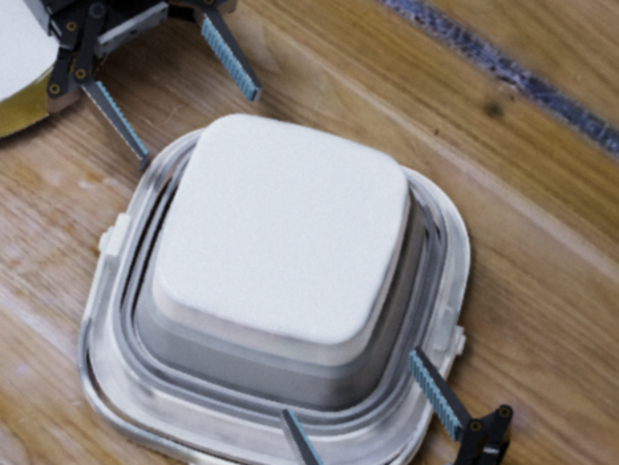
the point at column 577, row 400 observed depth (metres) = 1.5
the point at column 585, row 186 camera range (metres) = 1.6
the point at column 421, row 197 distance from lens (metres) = 1.5
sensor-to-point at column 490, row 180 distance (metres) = 1.6
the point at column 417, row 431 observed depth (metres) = 1.5
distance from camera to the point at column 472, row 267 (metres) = 1.5
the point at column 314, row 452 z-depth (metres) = 1.4
